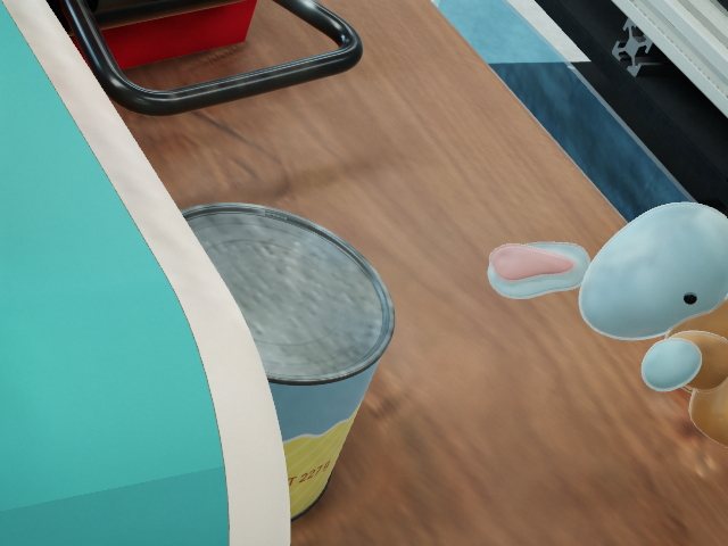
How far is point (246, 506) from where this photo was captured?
0.192 metres

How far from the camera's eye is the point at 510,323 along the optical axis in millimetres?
471

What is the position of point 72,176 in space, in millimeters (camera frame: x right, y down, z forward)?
(-41, -13, 208)

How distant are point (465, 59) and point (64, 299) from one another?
0.424 m

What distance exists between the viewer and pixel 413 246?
0.487 metres

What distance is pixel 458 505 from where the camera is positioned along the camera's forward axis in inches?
15.83

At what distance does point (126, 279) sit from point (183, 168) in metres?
0.289

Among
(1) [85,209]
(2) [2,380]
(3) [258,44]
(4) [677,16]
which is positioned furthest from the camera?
(4) [677,16]

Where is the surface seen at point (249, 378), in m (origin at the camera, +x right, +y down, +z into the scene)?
(-0.015, 0.014, 0.196)

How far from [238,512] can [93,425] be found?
2.3cm

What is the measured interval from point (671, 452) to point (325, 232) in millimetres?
136

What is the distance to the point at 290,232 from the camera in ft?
1.255

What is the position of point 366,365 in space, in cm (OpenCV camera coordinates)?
(0.1, 2.2, 35.0)

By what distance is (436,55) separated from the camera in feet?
1.940

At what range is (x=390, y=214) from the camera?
49.7 centimetres

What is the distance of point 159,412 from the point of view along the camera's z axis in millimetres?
187

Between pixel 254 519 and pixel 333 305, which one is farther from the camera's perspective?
pixel 333 305

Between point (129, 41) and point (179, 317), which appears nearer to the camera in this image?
point (179, 317)

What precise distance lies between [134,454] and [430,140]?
1.206 ft

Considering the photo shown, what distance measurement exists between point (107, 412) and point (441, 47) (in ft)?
1.420

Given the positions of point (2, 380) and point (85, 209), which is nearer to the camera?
point (2, 380)

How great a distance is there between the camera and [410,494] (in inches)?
15.73

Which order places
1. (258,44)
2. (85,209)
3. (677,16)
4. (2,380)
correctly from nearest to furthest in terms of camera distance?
(2,380) < (85,209) < (258,44) < (677,16)
